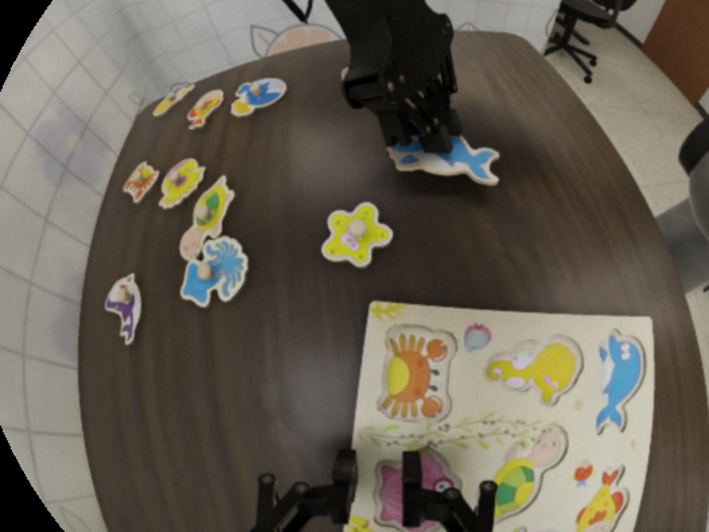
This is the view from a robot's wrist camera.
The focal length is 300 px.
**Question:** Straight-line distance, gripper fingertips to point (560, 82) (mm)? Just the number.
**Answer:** 416

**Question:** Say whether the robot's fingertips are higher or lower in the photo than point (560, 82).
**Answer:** lower

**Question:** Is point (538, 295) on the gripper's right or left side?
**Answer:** right

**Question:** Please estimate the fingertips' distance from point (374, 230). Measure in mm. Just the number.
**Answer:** 146

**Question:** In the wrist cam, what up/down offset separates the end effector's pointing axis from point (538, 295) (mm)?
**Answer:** up: 65

